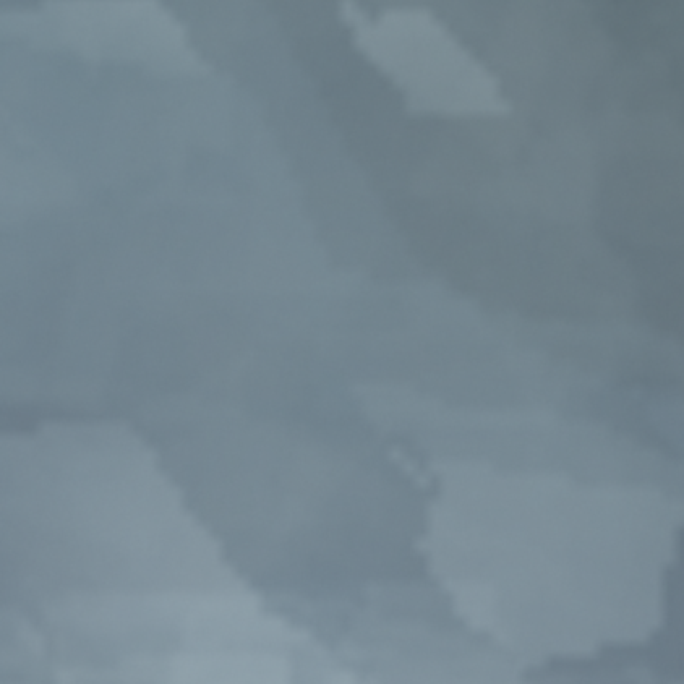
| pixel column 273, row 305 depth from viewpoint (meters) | 0.066 |
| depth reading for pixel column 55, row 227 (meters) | 0.067 |
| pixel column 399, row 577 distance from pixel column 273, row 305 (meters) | 0.016 |
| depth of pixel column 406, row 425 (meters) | 0.066 |
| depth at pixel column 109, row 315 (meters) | 0.067 |
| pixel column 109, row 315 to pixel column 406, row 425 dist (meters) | 0.017 |
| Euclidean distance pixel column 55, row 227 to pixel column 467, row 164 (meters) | 0.022 |
